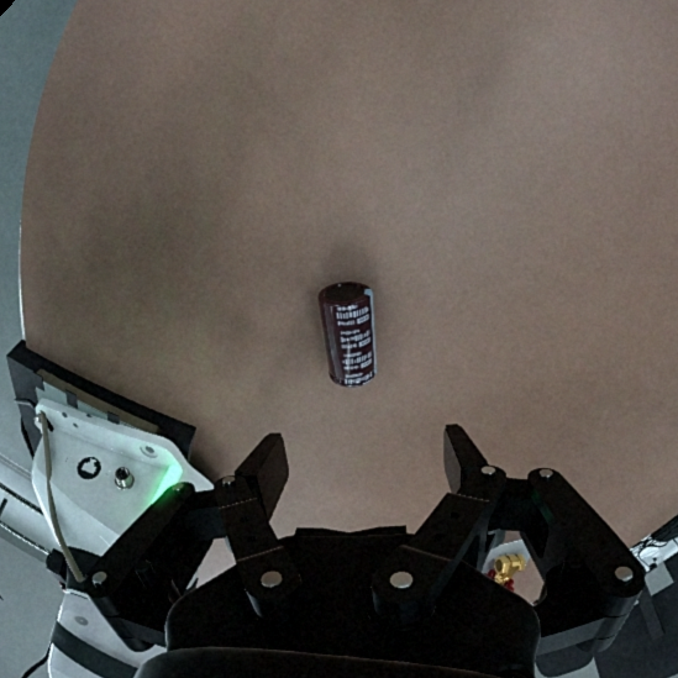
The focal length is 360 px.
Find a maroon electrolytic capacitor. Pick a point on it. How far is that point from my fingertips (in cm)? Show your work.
Where the fingertips would meet: pixel (364, 444), depth ~ 16.3 cm
Maroon electrolytic capacitor: pixel (346, 321), depth ~ 19.9 cm
Ahead = object depth - fingertip depth = 19.9 - 16.3 = 3.6 cm
Right of the fingertips ~ -1.3 cm
Down from the fingertips ~ -6.1 cm
Distance = sqrt(ahead**2 + right**2 + down**2) = sqrt(3.6**2 + (-1.3)**2 + (-6.1)**2) = 7.2 cm
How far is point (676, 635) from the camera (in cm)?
66.2
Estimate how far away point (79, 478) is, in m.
0.201
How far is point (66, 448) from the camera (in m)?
0.211
